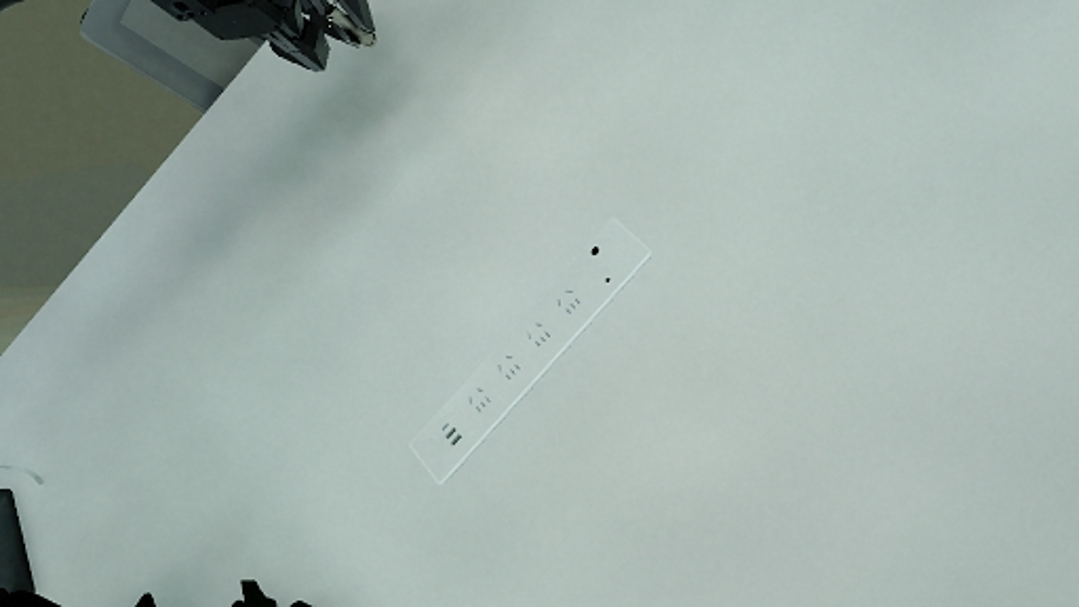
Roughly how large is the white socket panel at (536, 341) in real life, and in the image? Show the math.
Real size ≈ 29.2 cm
Endpoints: (424, 465), (634, 234)
Size in the image = √((634 − 424)² + (465 − 234)²) = 312 px
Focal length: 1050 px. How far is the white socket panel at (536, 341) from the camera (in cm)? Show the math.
Depth = focal length × real size / size in the image = 1050 × 29.2 / 312 = 98.3 cm
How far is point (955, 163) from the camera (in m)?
0.847
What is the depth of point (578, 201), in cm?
100.9
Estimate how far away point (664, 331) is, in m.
0.921
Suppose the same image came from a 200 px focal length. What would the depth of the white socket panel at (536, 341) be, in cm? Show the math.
Depth = focal length × real size / size in the image = 200 × 29.2 / 312 = 18.7 cm
